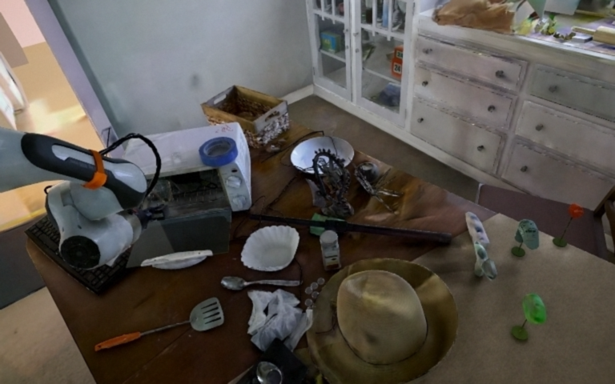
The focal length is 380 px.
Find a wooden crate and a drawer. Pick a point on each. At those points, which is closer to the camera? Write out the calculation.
Wooden crate: pixel (272, 111), depth ~ 142.2 cm
Drawer: pixel (507, 75), depth ~ 186.1 cm
Compare the depths: 142.2 < 186.1
Answer: wooden crate
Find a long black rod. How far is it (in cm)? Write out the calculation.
Pixel: (351, 228)
Edge pixels: (288, 222), (451, 239)
Size in the image = sqrt((451 - 288)**2 + (239 - 222)**2) = 164 px
True size ~ 44.3 cm
Depth = focal length * true size / size in the image = 380 * 44.3 / 164 = 102.6 cm
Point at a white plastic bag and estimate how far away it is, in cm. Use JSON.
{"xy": [287, 309], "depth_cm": 88.8}
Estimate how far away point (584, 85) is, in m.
1.609
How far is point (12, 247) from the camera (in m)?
2.267
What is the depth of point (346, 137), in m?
2.811
